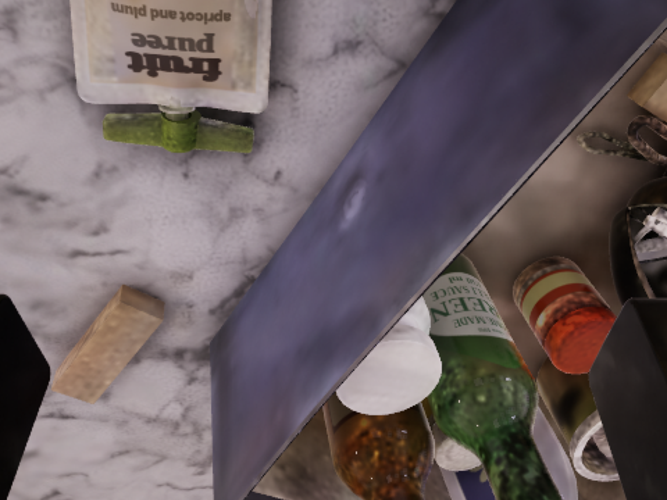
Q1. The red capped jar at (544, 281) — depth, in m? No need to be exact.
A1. Estimated at 0.35m.

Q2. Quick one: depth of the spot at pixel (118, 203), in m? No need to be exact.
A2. The spot at pixel (118, 203) sits about 0.30m away.

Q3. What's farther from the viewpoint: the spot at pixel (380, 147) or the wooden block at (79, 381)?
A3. The wooden block at (79, 381), it's more distant.

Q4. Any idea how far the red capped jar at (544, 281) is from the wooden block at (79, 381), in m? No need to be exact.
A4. It's about 0.26m.

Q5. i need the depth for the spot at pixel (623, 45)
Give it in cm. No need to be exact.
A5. Around 17cm.

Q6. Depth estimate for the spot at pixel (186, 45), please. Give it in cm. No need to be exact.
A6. 24cm from the camera.

